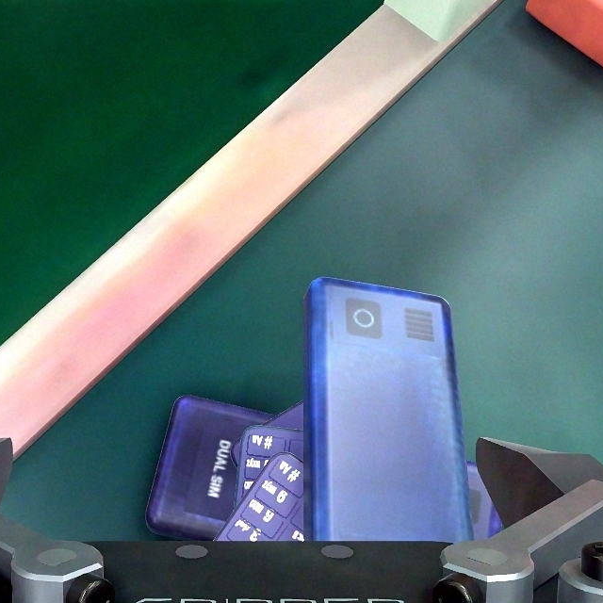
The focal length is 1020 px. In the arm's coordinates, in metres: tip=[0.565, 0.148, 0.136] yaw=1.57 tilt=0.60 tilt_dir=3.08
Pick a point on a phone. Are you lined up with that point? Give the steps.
Phone: pixel (399, 390)
Going straight down, the gripper lands at: (210, 556)
Error right in the image ≈ 0.063 m
Error up in the image ≈ 0.046 m
Image right, in the arm's axes = (cos(yaw), sin(yaw)) = (cos(1.57), sin(1.57)) = (0.001, 1.000)
Image up, in the arm's axes = (-sin(yaw), cos(yaw)) = (-1.000, 0.001)
Move = error right × image right + error up × image up = 0.063 × (0.001, 1.000) + 0.046 × (-1.000, 0.001) = (-0.046, 0.063) m
Target = tip + move = (0.565, 0.148) + (-0.046, 0.063) = (0.519, 0.211) m
Length of the move = √((-0.046)² + 0.063²) = 0.078 m
Lined up (within 0.02 m)? 0.078 ≥ 0.02, so no
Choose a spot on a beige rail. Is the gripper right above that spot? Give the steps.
Beige rail: pixel (366, 82)
Going straight down, the gripper lands at: (210, 556)
Error right in the image ≈ 0.073 m
Error up in the image ≈ 0.217 m
Image right, in the arm's axes = (cos(yaw), sin(yaw)) = (cos(1.57), sin(1.57)) = (0.001, 1.000)
Image up, in the arm's axes = (-sin(yaw), cos(yaw)) = (-1.000, 0.001)
Move = error right × image right + error up × image up = 0.073 × (0.001, 1.000) + 0.217 × (-1.000, 0.001) = (-0.217, 0.073) m
Target = tip + move = (0.565, 0.148) + (-0.217, 0.073) = (0.348, 0.221) m
Length of the move = √((-0.217)² + 0.073²) = 0.229 m
Lined up (within 0.02 m)? 0.229 ≥ 0.02, so no
